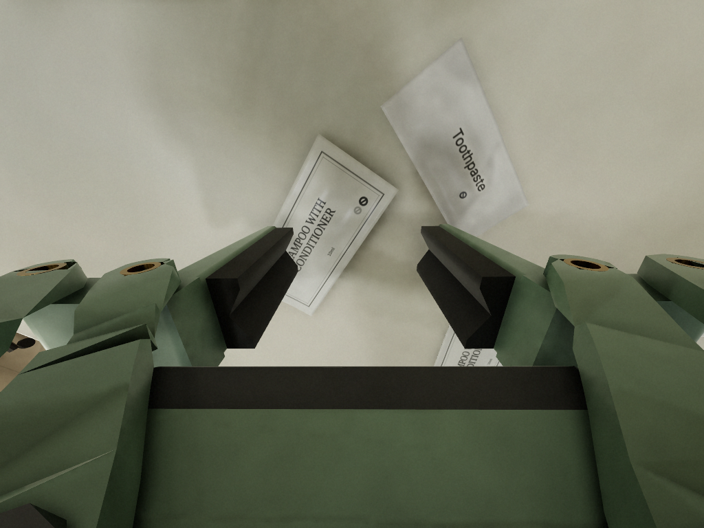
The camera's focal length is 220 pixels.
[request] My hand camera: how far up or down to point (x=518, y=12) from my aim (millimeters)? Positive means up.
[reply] 91
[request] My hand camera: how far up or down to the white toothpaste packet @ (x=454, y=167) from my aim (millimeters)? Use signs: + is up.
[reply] 35
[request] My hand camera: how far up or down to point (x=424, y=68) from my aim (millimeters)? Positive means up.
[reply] 74
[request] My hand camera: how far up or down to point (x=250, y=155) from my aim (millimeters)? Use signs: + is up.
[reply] 40
